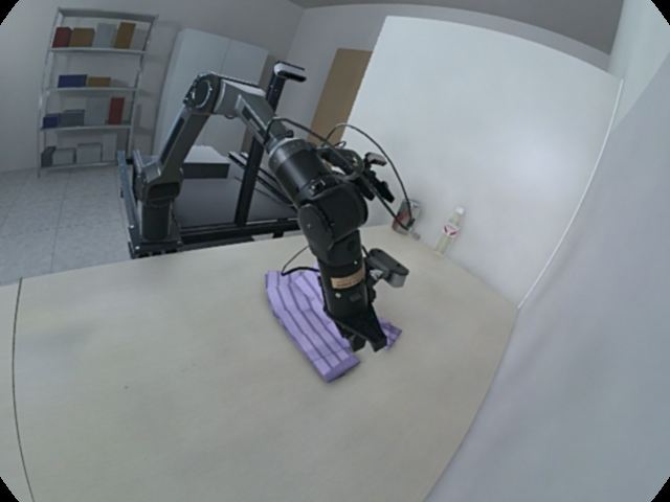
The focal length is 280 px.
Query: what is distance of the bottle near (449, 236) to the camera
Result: 42.7 in.
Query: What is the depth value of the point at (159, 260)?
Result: 21.4 in.
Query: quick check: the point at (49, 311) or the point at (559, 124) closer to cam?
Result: The point at (49, 311).
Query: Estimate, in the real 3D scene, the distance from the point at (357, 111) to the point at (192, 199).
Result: 38.5 in.
